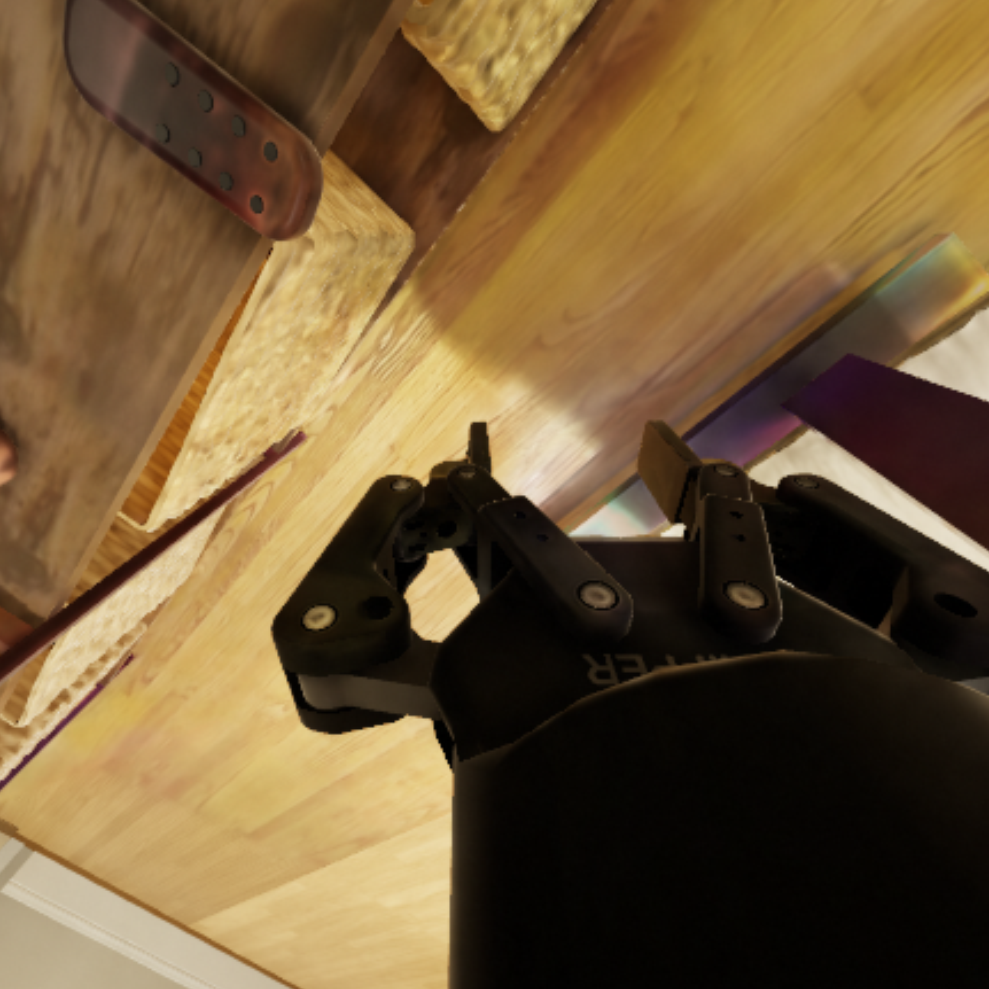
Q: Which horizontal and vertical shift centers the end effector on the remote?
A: 6.0 in left and 4.5 in up.
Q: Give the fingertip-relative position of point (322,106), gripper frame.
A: 3.9 in left, 4.5 in up and 3.2 in forward.
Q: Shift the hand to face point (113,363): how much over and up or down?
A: 9.6 in left and 0.1 in up.
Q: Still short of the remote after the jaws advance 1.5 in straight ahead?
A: Yes.
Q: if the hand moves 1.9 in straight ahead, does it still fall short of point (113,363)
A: Yes.
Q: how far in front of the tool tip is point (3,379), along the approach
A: Approx. 4.3 in.
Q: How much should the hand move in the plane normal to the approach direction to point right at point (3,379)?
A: 12.8 in left and 0.5 in down.
